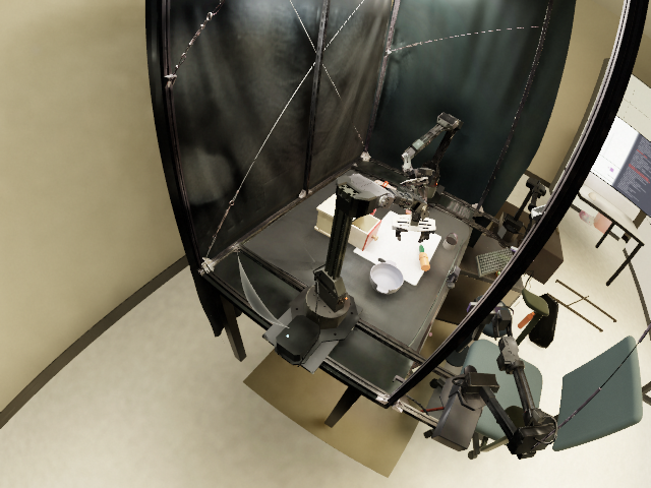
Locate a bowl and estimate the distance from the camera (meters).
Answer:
(386, 284), 0.989 meters

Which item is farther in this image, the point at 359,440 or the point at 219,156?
the point at 359,440

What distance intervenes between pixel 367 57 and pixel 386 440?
193.6cm

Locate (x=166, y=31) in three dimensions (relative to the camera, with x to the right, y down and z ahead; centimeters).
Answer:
(-33.6, -45.0, 41.3)

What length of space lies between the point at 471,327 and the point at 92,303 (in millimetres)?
1824

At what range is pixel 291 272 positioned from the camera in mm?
977

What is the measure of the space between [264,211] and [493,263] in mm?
1324

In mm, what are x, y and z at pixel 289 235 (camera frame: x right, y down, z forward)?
(-143, -34, 1119)

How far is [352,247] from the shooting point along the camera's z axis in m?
1.112

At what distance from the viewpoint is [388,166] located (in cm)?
163.5

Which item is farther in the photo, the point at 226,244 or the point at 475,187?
the point at 475,187

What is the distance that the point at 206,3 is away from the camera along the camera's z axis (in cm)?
45.8

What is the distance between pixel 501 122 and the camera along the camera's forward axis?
3.671 ft

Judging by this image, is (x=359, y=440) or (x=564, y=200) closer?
(x=564, y=200)

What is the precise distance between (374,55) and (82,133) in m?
1.448

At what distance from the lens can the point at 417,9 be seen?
3.334 ft

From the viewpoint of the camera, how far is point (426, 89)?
4.118 feet

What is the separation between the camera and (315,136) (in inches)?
46.32
